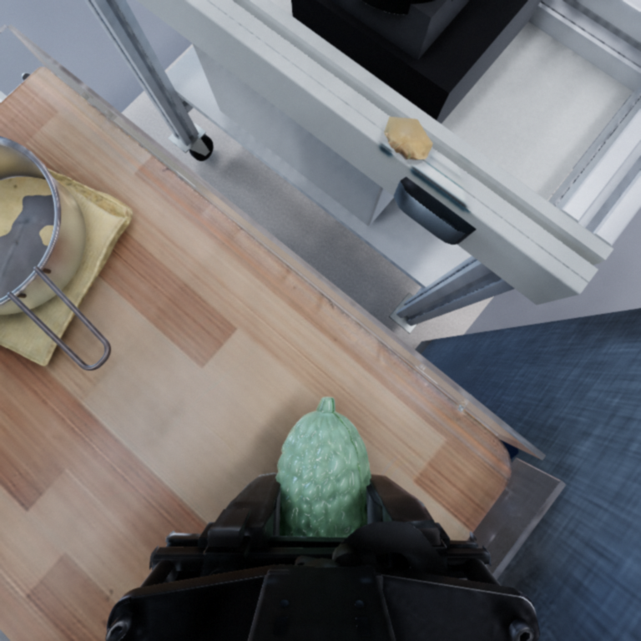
Measured at the fingertips, my distance to the silver metal pan at (x=20, y=275) is 21 cm.
Measured left/right from the fingertips, the yellow folded cloth at (x=105, y=211) sits 13 cm left.
The distance from the camera to the yellow folded cloth at (x=105, y=211) is 18 cm.
Per the wrist feed, pointing the jaws at the yellow folded cloth at (x=105, y=211) needs a move up.
